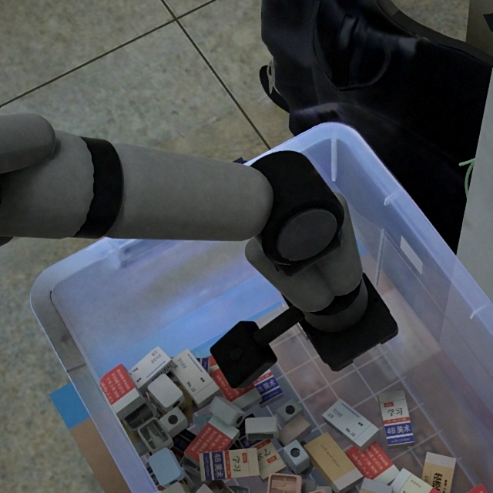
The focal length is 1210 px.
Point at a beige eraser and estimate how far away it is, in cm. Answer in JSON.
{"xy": [325, 447], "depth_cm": 103.7}
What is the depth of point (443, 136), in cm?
104.0
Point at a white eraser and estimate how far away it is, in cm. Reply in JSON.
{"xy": [186, 363], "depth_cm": 106.2}
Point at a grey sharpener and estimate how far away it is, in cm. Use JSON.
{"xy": [288, 415], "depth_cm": 104.9}
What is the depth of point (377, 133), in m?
1.052
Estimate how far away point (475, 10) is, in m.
1.324
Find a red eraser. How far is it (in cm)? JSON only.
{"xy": [214, 430], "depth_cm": 104.1}
